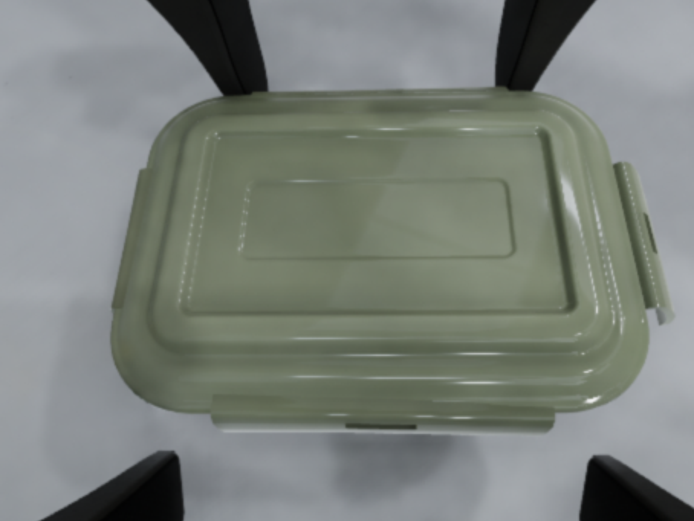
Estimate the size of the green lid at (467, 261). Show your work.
Physical size ≈ 14.7 cm
Edge pixels: (121, 261), (661, 261)
Apparent size = 661 - 121 = 540 px
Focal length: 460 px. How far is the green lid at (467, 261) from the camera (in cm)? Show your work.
Distance from the camera = focal length × physical size / apparent size = 460 × 14.7 / 540 = 12.5 cm
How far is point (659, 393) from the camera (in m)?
0.165
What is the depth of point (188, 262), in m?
0.120
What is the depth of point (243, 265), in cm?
12.1
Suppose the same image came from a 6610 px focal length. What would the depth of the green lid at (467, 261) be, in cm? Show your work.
Distance from the camera = focal length × physical size / apparent size = 6610 × 14.7 / 540 = 179.9 cm
